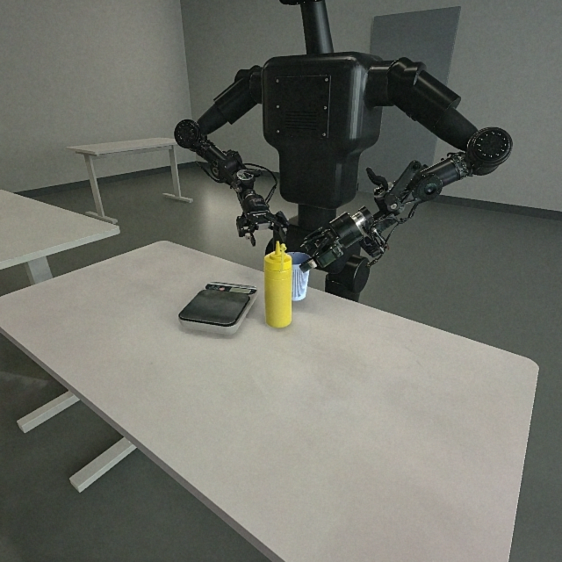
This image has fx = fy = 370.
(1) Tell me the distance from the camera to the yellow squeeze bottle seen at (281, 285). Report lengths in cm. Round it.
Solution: 81 cm
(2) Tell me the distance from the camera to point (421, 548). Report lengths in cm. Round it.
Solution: 44 cm
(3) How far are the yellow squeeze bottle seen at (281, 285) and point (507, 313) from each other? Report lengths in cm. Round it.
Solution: 208 cm
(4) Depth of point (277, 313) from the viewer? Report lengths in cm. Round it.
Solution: 84 cm
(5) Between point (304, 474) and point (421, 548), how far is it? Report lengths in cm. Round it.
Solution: 17 cm
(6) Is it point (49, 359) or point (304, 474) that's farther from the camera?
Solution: point (49, 359)
